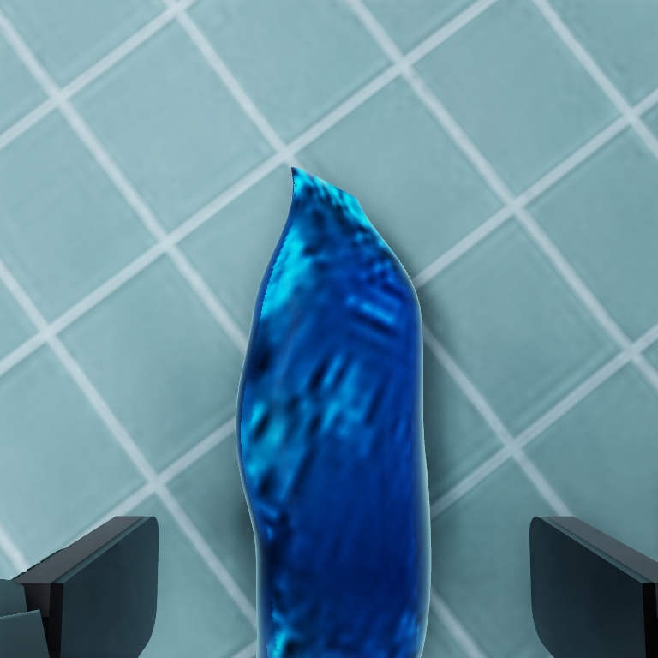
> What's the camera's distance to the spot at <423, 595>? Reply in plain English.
Its depth is about 10.9 centimeters.
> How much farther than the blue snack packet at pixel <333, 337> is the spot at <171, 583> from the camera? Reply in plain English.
Around 3.5 centimeters deeper.
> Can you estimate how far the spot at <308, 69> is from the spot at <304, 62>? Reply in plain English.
Straight line: 0.2 centimeters.
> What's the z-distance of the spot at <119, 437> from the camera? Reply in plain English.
It's about 13.9 centimeters away.
